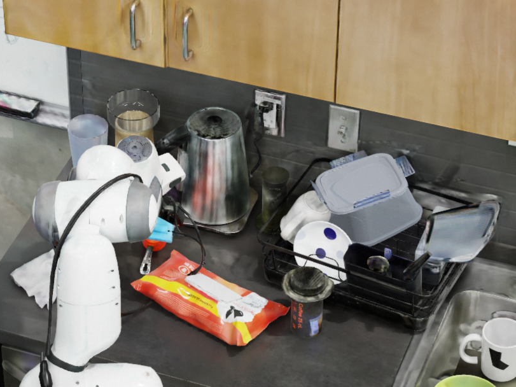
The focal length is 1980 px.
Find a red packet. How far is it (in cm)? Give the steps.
Position in the image: (209, 312)
Edge pixels: (150, 272), (265, 328)
Size in the image = sqrt((265 - 150)^2 + (328 - 272)^2) = 128 px
True size: about 27.2 cm
Distance = focal length * true size / size in the image = 1980 * 27.2 / 128 = 420.8 cm
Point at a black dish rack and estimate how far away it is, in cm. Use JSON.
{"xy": [285, 254], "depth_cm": 411.1}
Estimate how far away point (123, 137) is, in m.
4.247
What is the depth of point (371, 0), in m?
3.577
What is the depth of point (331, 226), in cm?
401.7
